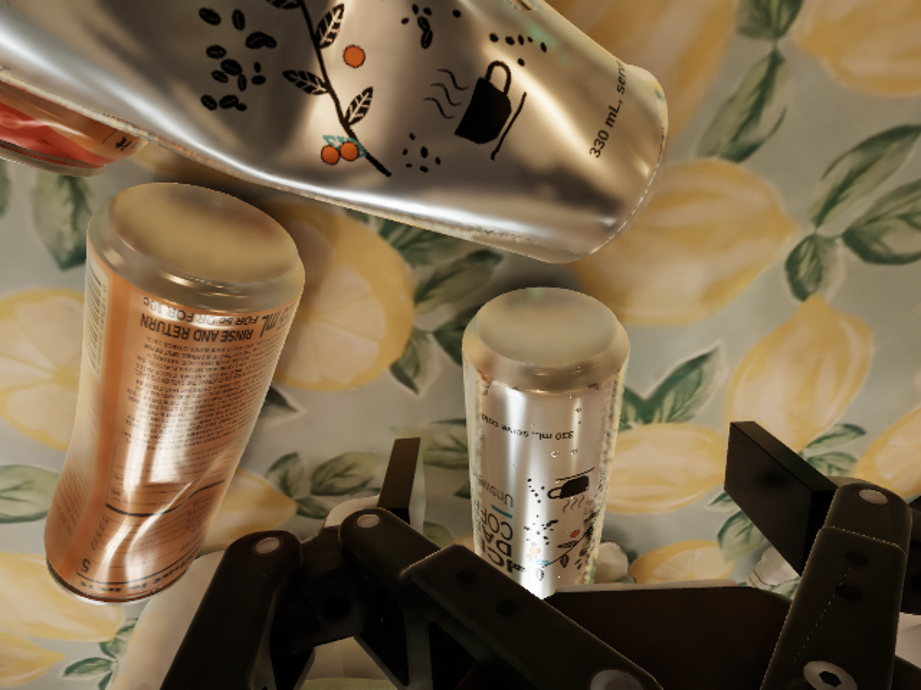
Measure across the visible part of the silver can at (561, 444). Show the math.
Real size ≈ 5.2 cm
Edges: (467, 430), (614, 453)
Size in the image = √((614 - 467)² + (453 - 430)²) = 149 px
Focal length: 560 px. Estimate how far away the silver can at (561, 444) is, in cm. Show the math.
Distance = focal length · real size / size in the image = 560 · 5.2 / 149 = 19.5 cm
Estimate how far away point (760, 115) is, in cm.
18.1
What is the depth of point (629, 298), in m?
0.217
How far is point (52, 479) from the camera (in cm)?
24.0
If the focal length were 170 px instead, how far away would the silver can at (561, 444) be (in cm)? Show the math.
Distance = focal length · real size / size in the image = 170 · 5.2 / 149 = 5.9 cm
